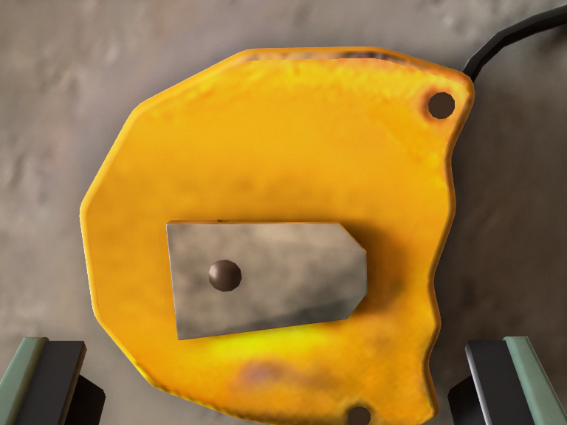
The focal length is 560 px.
The picture puts point column 247, row 364 at a depth of 10.8 centimeters.
From the viewpoint of this photo, point column 506, row 249 is 13.5 centimeters away.
In this image, the depth of point column 473, row 135 is roughly 12.9 centimeters.
Relative to the camera, point column 31, row 16 sits at a depth of 12.3 centimeters.
Between point column 473, row 135 and point column 424, row 37, the distance is 2.5 centimeters.
Point column 247, row 364 and point column 506, row 249 are 6.9 centimeters apart.
